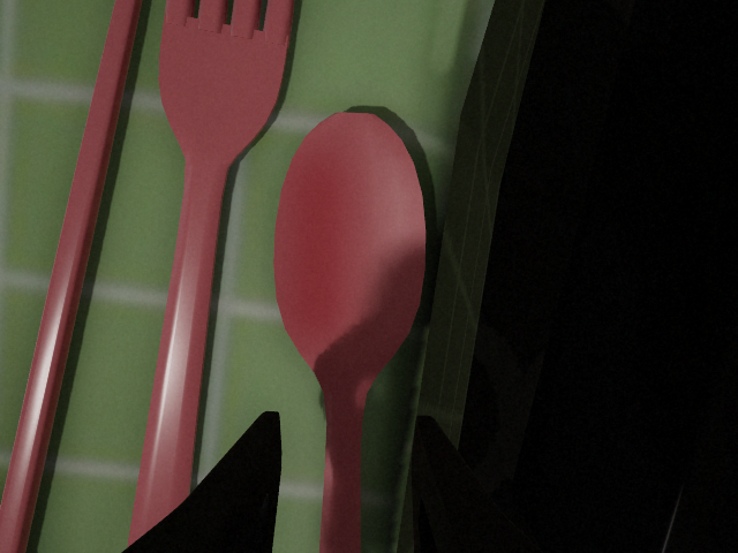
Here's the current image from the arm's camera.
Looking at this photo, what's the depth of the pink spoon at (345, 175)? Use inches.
4.7 inches
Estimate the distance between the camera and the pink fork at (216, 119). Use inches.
4.6 inches
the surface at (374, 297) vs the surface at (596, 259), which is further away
the surface at (596, 259)
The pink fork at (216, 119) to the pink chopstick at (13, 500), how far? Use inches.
3.8 inches
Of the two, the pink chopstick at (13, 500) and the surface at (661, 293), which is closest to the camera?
the pink chopstick at (13, 500)
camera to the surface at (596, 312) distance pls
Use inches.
15.7 inches
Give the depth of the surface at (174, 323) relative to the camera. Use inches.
4.8 inches
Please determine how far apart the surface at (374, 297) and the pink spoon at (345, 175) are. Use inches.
1.1 inches
